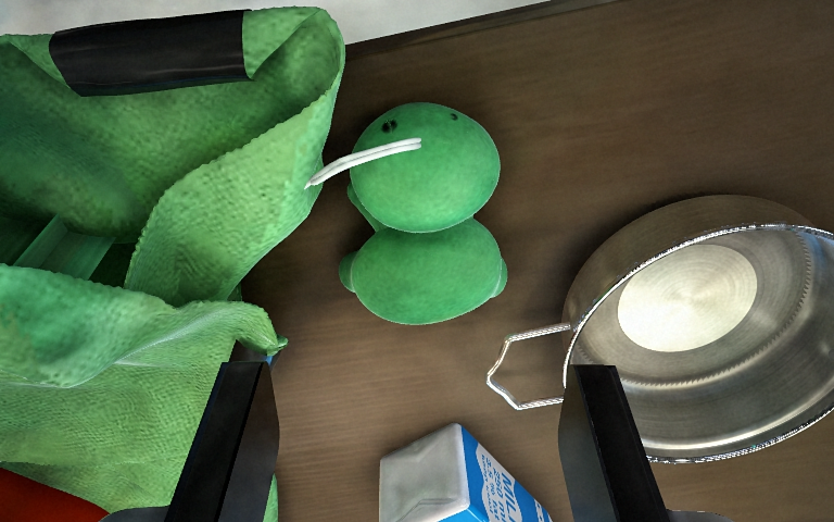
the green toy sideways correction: right: 1 centimeter
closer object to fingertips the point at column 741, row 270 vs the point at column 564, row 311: the point at column 564, row 311
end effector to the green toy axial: 6 centimeters
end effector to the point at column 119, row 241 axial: 6 centimeters
